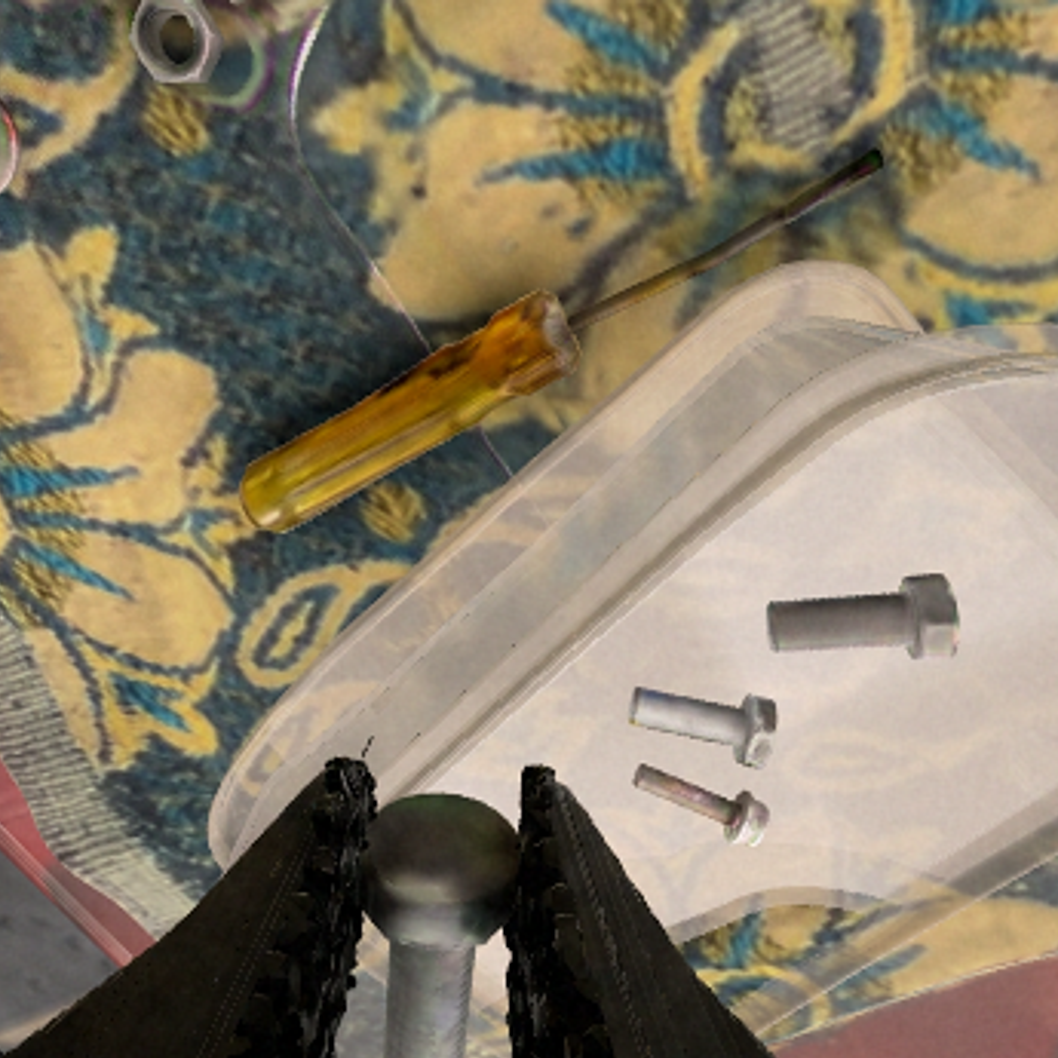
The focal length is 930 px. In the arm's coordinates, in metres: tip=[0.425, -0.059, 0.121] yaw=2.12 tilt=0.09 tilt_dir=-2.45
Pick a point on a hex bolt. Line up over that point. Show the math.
Hex bolt: pixel (746, 719)
Going straight down, the gripper lands at: (481, 443)
Error right in the picture ~ 0.068 m
Error up in the picture ~ -0.057 m
Picture right, in the arm's axes = (cos(yaw), sin(yaw)) = (cos(2.12), sin(2.12)) = (-0.522, 0.853)
Picture up, in the arm's axes = (-sin(yaw), cos(yaw)) = (-0.853, -0.522)
Move = error right * picture right + error up * picture up = 0.068 * (-0.522, 0.853) + (-0.057) * (-0.853, -0.522) = (0.013, 0.088) m
Goal = tip + move = (0.425, -0.059) + (0.013, 0.088) = (0.438, 0.029) m
Distance to move = sqrt(0.013**2 + 0.088**2) = 0.089 m
Lined up already (within 0.02 m)? 0.089 >= 0.02, so no
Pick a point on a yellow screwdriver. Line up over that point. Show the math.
Yellow screwdriver: pixel (292, 476)
Going straight down, the gripper lands at: (481, 443)
Error right in the picture ~ -0.039 m
Error up in the picture ~ -0.005 m
Picture right, in the arm's axes = (cos(yaw), sin(yaw)) = (cos(2.12), sin(2.12)) = (-0.522, 0.853)
Picture up, in the arm's axes = (-sin(yaw), cos(yaw)) = (-0.853, -0.522)
Move = error right * picture right + error up * picture up = -0.039 * (-0.522, 0.853) + (-0.005) * (-0.853, -0.522) = (0.025, -0.031) m
Goal = tip + move = (0.425, -0.059) + (0.025, -0.031) = (0.450, -0.090) m
Distance to move = sqrt(0.025**2 + (-0.031)**2) = 0.040 m
Lined up already (within 0.02 m)? 0.040 >= 0.02, so no
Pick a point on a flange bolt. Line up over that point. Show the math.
Flange bolt: pixel (746, 820)
Going straight down, the gripper lands at: (481, 443)
Error right in the picture ~ 0.074 m
Error up in the picture ~ -0.085 m
Picture right, in the arm's axes = (cos(yaw), sin(yaw)) = (cos(2.12), sin(2.12)) = (-0.522, 0.853)
Picture up, in the arm's axes = (-sin(yaw), cos(yaw)) = (-0.853, -0.522)
Move = error right * picture right + error up * picture up = 0.074 * (-0.522, 0.853) + (-0.085) * (-0.853, -0.522) = (0.034, 0.107) m
Goal = tip + move = (0.425, -0.059) + (0.034, 0.107) = (0.459, 0.048) m
Distance to move = sqrt(0.034**2 + 0.107**2) = 0.112 m
Lined up already (within 0.02 m)? 0.112 >= 0.02, so no
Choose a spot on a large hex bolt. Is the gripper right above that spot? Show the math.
Large hex bolt: pixel (857, 624)
Going straight down, the gripper lands at: (481, 443)
Error right in the picture ~ 0.087 m
Error up in the picture ~ -0.027 m
Picture right, in the arm's axes = (cos(yaw), sin(yaw)) = (cos(2.12), sin(2.12)) = (-0.522, 0.853)
Picture up, in the arm's axes = (-sin(yaw), cos(yaw)) = (-0.853, -0.522)
Move = error right * picture right + error up * picture up = 0.087 * (-0.522, 0.853) + (-0.027) * (-0.853, -0.522) = (-0.022, 0.088) m
Goal = tip + move = (0.425, -0.059) + (-0.022, 0.088) = (0.403, 0.029) m
Distance to move = sqrt((-0.022)**2 + 0.088**2) = 0.091 m
Lined up (within 0.02 m)? 0.091 >= 0.02, so no
